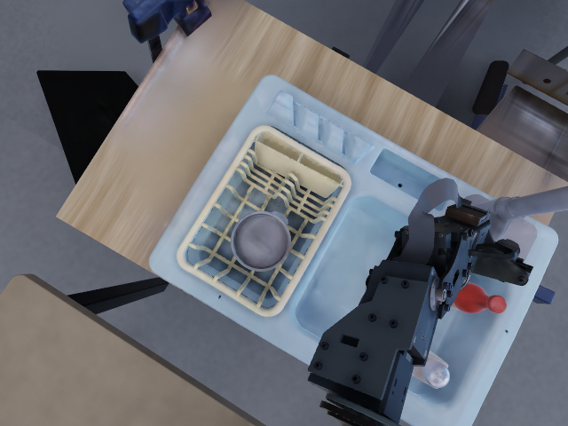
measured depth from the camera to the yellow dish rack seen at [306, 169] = 41.3 cm
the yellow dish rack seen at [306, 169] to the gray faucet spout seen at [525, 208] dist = 21.5 cm
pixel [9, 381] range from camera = 48.5 cm
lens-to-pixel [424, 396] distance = 42.8 cm
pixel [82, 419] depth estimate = 48.3 cm
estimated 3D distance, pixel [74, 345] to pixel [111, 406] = 9.6 cm
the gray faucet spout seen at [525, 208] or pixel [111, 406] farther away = pixel [111, 406]
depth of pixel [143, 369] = 49.2 cm
